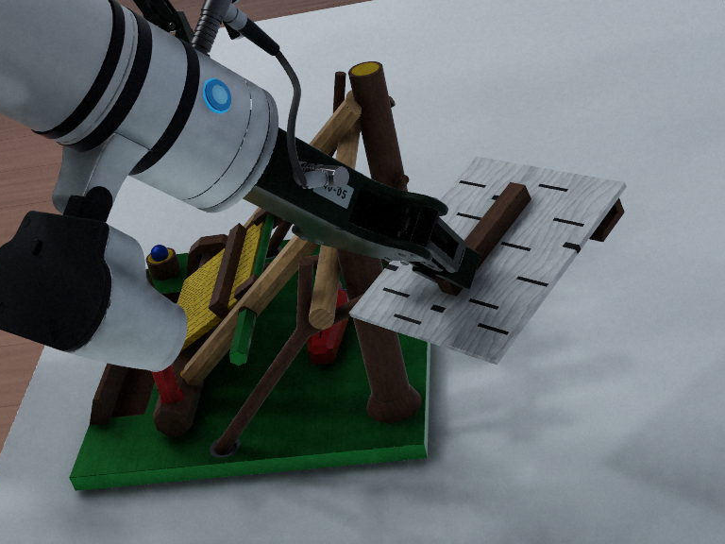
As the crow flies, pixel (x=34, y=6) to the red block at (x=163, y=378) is 37.2 cm.
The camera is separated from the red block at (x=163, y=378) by 73.5 cm.
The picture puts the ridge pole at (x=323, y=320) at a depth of 64.4 cm.
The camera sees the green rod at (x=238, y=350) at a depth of 69.3 cm.
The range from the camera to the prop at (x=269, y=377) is 69.1 cm.
